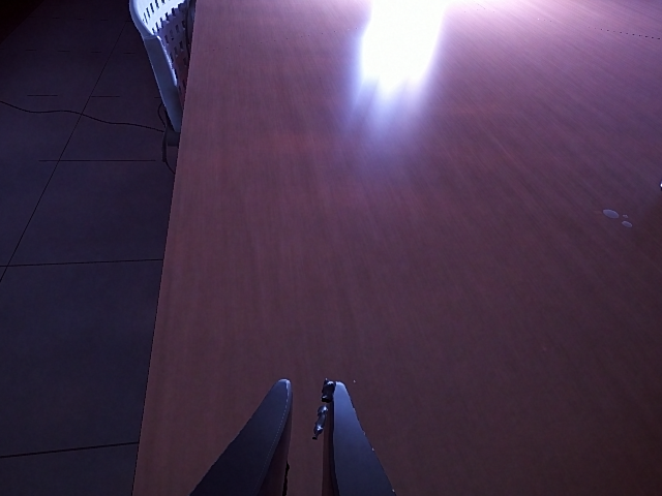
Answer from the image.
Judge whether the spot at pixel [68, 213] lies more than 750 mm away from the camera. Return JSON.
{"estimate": true}
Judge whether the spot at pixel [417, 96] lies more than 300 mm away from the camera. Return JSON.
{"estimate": true}
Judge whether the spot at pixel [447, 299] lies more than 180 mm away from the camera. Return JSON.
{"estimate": true}
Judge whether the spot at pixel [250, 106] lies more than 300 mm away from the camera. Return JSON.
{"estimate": true}
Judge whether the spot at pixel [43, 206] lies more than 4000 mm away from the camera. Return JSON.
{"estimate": false}
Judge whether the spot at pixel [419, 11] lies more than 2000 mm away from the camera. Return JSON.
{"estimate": false}
